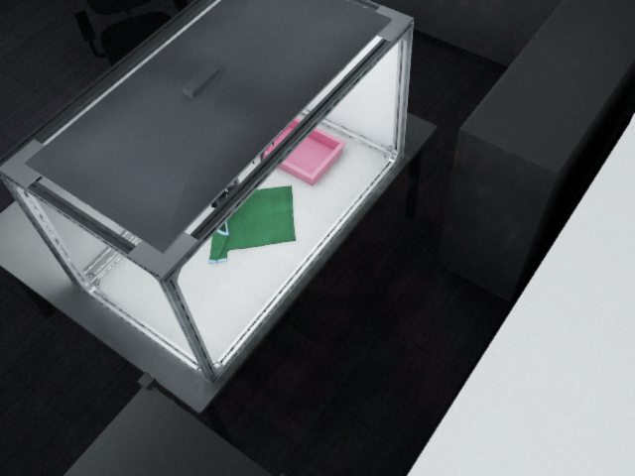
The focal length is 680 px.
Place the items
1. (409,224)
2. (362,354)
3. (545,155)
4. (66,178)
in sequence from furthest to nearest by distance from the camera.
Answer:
(409,224)
(362,354)
(545,155)
(66,178)

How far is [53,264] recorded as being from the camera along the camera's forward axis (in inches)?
119.90

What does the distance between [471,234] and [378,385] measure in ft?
2.914

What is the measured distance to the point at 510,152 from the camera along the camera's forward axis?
9.211 feet

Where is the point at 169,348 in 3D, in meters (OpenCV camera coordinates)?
(-0.596, 0.445, 2.734)

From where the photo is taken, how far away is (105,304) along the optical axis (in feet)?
9.402

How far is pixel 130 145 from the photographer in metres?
2.301

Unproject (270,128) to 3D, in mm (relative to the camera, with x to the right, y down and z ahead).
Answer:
(-160, -373, 2311)

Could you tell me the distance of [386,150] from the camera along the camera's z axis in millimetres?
3264

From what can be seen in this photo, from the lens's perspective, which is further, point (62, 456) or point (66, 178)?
point (62, 456)

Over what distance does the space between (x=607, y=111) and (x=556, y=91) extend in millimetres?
361

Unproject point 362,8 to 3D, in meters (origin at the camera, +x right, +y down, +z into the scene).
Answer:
(0.176, -0.893, 2.645)

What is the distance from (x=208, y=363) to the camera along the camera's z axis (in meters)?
2.573

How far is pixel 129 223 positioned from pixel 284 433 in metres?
1.612

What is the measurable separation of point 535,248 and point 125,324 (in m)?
1.980

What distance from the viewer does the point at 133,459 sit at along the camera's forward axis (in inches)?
58.03

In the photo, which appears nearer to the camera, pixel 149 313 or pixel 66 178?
pixel 66 178

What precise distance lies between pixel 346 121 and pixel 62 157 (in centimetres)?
149.2

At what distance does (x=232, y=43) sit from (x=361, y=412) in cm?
185.4

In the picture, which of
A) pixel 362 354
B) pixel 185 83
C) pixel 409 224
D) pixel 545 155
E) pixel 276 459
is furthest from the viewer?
pixel 409 224

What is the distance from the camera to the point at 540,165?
275.9cm

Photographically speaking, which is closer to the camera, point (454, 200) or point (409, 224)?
point (454, 200)

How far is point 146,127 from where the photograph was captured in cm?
234.5
